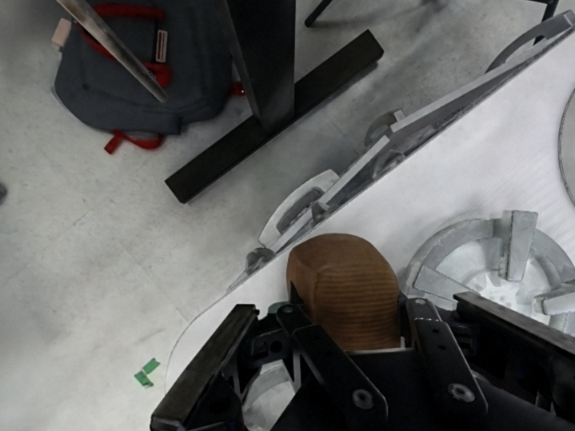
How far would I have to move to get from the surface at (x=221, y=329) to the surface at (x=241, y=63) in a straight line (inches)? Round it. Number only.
14
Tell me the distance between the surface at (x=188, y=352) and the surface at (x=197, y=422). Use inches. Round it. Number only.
6
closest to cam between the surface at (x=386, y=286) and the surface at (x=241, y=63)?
surface at (x=386, y=286)
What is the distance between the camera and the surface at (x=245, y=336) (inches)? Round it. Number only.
4
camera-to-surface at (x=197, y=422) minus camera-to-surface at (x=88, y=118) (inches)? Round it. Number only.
-22
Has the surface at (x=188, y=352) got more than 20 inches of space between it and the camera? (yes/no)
No
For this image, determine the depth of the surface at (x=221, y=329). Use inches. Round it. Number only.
4
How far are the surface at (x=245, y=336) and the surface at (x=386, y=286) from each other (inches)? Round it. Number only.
3
